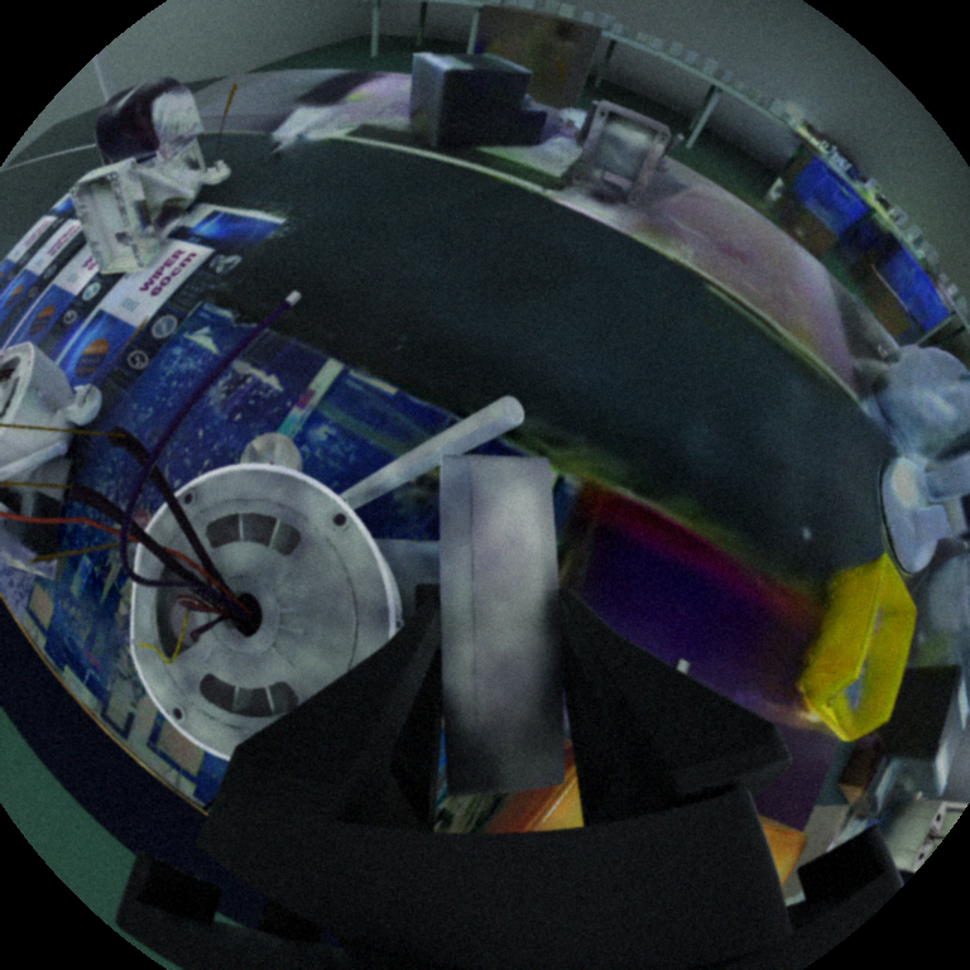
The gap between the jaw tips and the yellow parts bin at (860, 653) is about 0.36 meters.
